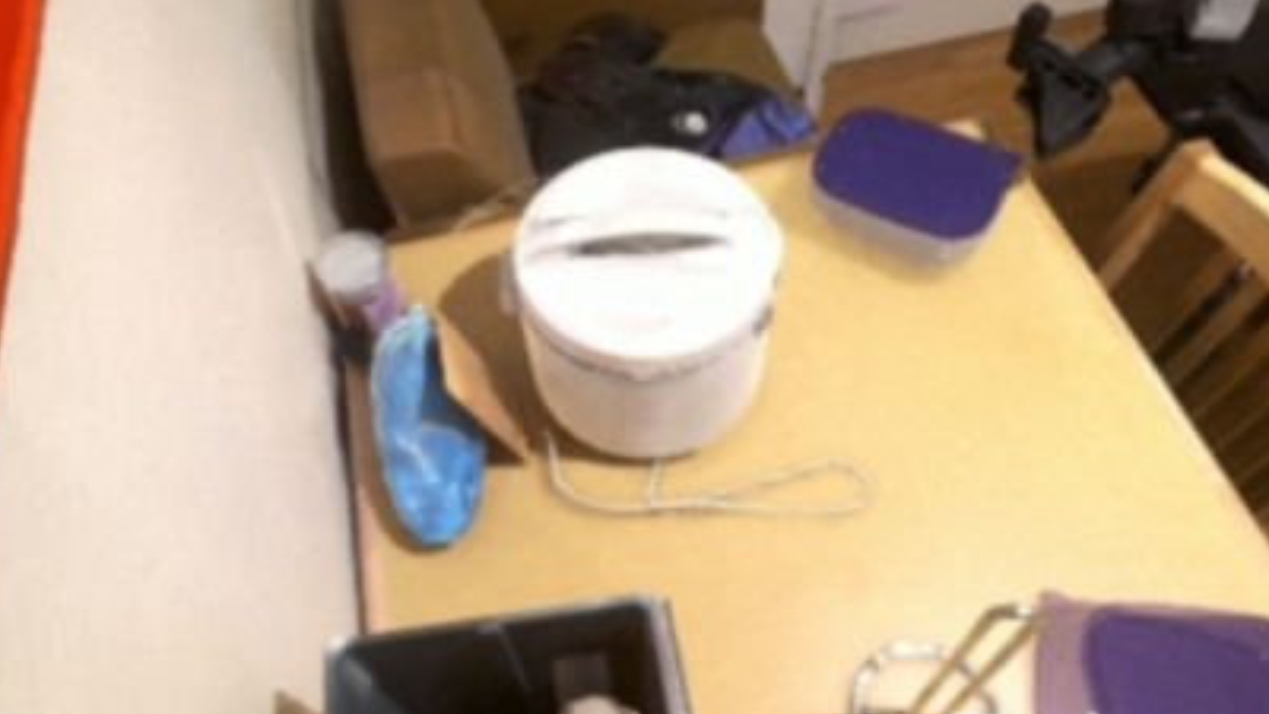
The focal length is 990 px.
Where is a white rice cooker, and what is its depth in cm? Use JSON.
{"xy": [655, 357], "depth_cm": 89.6}
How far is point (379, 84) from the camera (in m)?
1.394
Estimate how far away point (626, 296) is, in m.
0.937
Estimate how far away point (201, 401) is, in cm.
72.2
